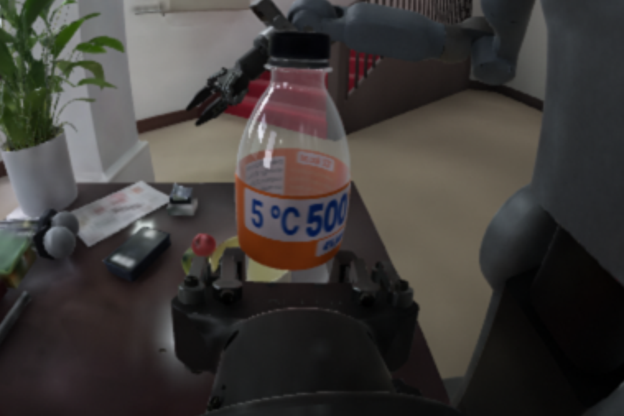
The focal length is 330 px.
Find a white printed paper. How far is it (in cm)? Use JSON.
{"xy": [116, 204], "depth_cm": 64.5}
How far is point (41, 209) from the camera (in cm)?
58.4
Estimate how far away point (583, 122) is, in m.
0.135
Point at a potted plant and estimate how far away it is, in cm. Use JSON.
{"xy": [41, 181], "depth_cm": 56.6}
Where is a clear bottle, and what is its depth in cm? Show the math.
Pixel: (288, 181)
Endpoints: (235, 170), (350, 170)
Apparent span = 350 - 235 = 115 px
True span ≈ 5.8 cm
Distance from the camera = focal length · true span / apparent span = 330 · 5.8 / 115 = 16.6 cm
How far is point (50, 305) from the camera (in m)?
0.384
